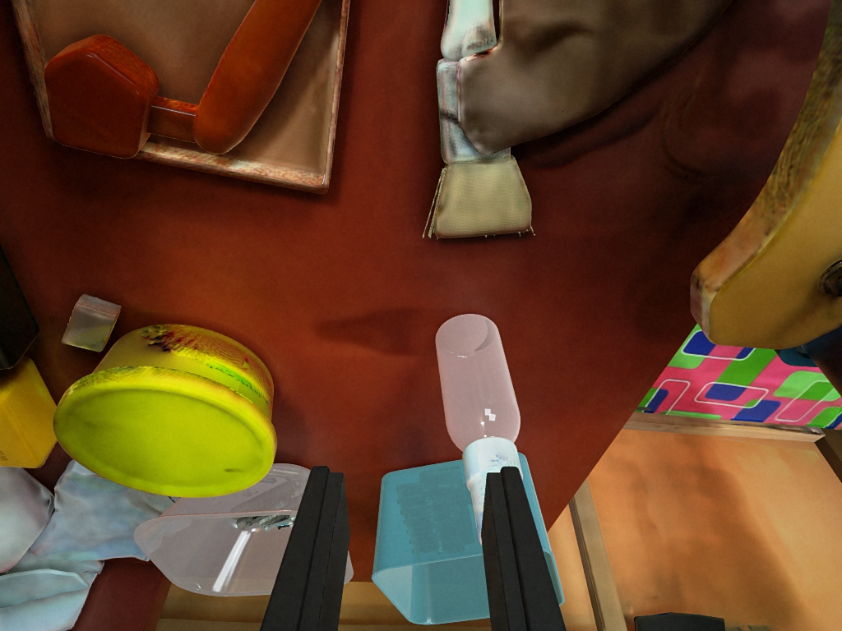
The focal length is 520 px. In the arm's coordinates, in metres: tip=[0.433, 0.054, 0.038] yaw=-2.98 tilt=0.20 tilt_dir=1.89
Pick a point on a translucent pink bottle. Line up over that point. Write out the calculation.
Translucent pink bottle: pixel (465, 384)
Spot straight below the gripper: (407, 219)
Gap right in the image ~ 0.023 m
Gap up in the image ~ -0.053 m
Image right, in the arm's axes = (cos(yaw), sin(yaw)) = (cos(-2.98), sin(-2.98)) = (-0.987, -0.161)
Image up, in the arm's axes = (-sin(yaw), cos(yaw)) = (0.161, -0.987)
Move = gap right * image right + gap up * image up = 0.023 * (-0.987, -0.161) + (-0.053) * (0.161, -0.987) = (-0.031, 0.049) m
New position = tip + move = (0.433, 0.054) + (-0.031, 0.049) = (0.402, 0.103) m
Distance to move = sqrt((-0.031)**2 + 0.049**2) = 0.058 m
Lined up already (within 0.02 m)? 0.058 >= 0.02, so no
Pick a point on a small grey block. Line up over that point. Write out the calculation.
Small grey block: pixel (91, 321)
Spot straight below the gripper: (407, 219)
Gap right in the image ~ -0.140 m
Gap up in the image ~ -0.044 m
Image right, in the arm's axes = (cos(yaw), sin(yaw)) = (cos(-2.98), sin(-2.98)) = (-0.987, -0.161)
Image up, in the arm's axes = (-sin(yaw), cos(yaw)) = (0.161, -0.987)
Move = gap right * image right + gap up * image up = -0.140 * (-0.987, -0.161) + (-0.044) * (0.161, -0.987) = (0.131, 0.066) m
New position = tip + move = (0.433, 0.054) + (0.131, 0.066) = (0.564, 0.120) m
Distance to move = sqrt(0.131**2 + 0.066**2) = 0.147 m
Lined up already (within 0.02 m)? 0.147 >= 0.02, so no
